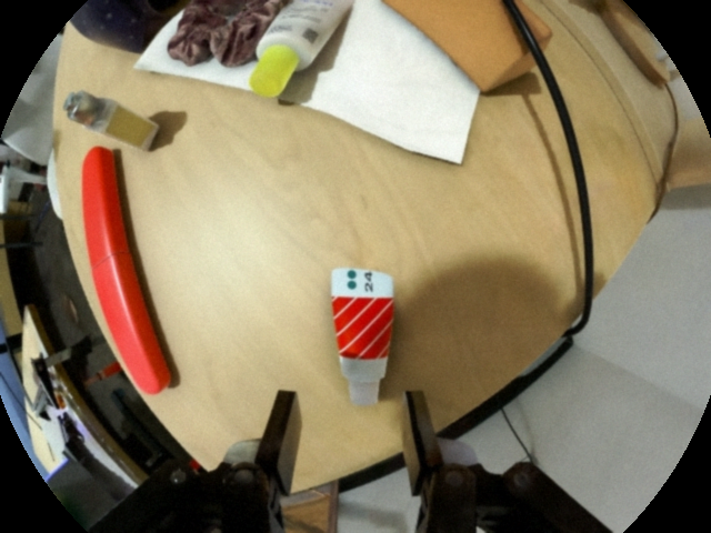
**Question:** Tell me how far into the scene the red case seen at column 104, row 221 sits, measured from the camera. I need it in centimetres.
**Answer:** approx. 12.3 centimeters

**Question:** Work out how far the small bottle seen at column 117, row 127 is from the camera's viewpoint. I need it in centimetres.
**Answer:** approx. 9.9 centimeters

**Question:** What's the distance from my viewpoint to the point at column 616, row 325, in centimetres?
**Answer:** approx. 53.6 centimeters

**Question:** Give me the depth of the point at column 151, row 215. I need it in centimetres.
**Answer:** approx. 14.3 centimeters

